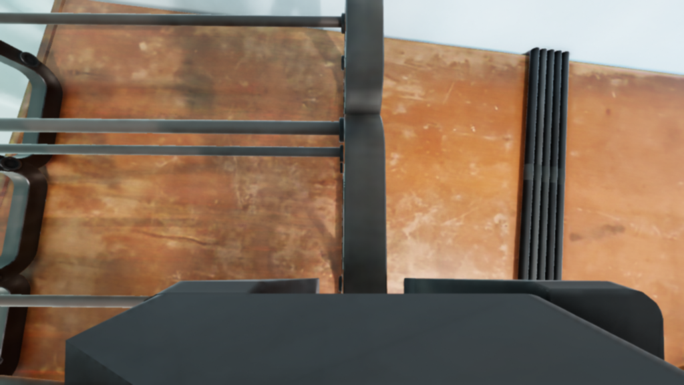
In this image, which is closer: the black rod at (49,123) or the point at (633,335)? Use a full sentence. Comparing the black rod at (49,123) with the point at (633,335), the nearer to the camera is the point at (633,335).
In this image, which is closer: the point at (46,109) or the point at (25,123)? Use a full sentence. Comparing the point at (46,109) with the point at (25,123), the nearer to the camera is the point at (25,123).
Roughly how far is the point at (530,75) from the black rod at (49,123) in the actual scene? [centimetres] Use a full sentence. The point at (530,75) and the black rod at (49,123) sit about 55 centimetres from each other.
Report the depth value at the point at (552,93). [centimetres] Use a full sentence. The estimated depth of the point at (552,93) from the camera is 31 centimetres.
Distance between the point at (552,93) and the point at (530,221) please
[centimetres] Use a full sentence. The real-world distance between the point at (552,93) and the point at (530,221) is approximately 20 centimetres.
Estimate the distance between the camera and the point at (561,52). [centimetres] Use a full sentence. The point at (561,52) has a depth from the camera of 32 centimetres.
